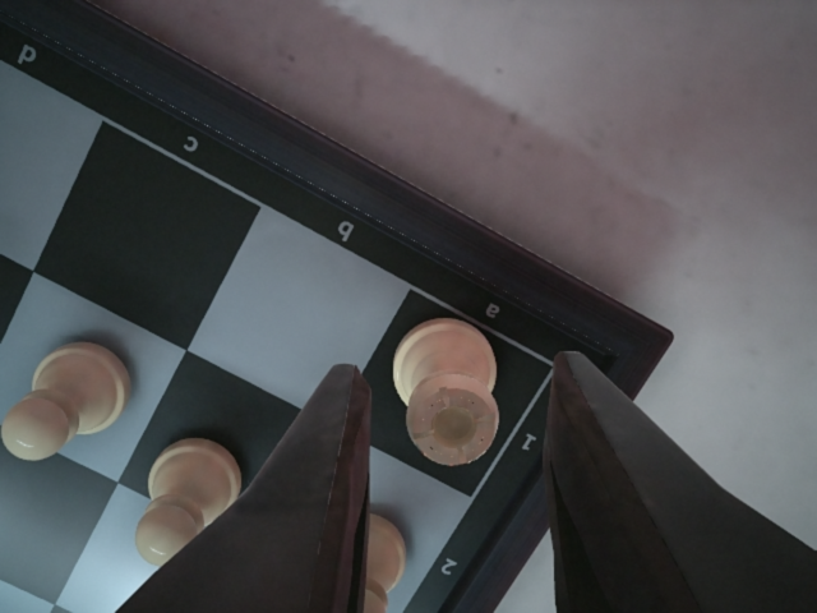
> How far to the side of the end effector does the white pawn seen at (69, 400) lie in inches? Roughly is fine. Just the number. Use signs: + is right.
-2
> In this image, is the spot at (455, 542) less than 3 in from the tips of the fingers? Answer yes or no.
Yes
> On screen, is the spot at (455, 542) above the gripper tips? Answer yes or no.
No
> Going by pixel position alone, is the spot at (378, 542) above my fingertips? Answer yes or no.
No
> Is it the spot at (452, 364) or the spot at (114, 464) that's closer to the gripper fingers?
spot at (452, 364)
